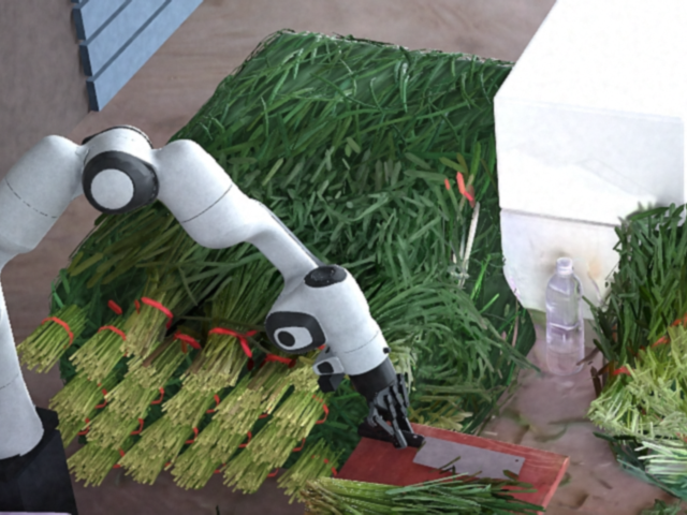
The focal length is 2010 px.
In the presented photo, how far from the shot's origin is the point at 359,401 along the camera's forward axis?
11.947 feet

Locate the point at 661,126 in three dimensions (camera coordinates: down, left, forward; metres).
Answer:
(-0.239, -0.578, 3.651)

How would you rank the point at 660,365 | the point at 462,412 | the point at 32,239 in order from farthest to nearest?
the point at 462,412 > the point at 660,365 > the point at 32,239

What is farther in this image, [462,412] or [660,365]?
[462,412]

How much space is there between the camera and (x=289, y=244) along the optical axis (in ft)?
11.111

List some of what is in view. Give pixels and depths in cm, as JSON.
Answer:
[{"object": "water bottle", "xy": [564, 303], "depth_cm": 384.4}]

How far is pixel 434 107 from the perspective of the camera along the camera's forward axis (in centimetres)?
393.9

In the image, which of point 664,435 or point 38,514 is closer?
point 38,514

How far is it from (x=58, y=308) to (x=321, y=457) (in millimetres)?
559

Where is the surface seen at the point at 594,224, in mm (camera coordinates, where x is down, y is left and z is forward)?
(-62, -478, 3835)

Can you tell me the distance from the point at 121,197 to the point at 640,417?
1070 millimetres

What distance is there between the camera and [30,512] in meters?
3.526

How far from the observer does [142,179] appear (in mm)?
3188

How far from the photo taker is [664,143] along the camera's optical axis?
3668mm

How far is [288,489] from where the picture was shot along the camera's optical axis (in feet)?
12.043

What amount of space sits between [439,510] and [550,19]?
1.199 meters

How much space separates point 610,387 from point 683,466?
19.8 centimetres

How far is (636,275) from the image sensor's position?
370.8 centimetres
